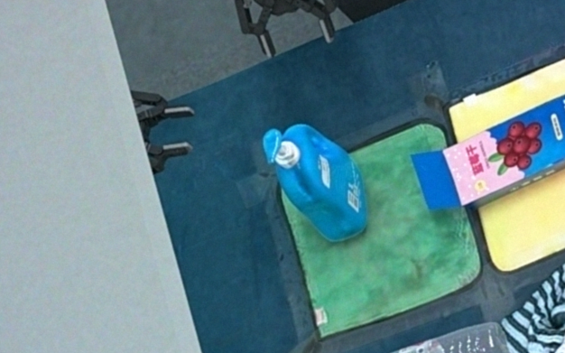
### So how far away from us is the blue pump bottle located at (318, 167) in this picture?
4.51 m.

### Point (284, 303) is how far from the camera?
4.68 m.

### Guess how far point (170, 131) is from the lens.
4.86 m.

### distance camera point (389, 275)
4.62 m.

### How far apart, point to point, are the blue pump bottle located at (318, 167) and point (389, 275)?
0.23 m.

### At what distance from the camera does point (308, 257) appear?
4.69 m.

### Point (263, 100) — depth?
4.82 m.

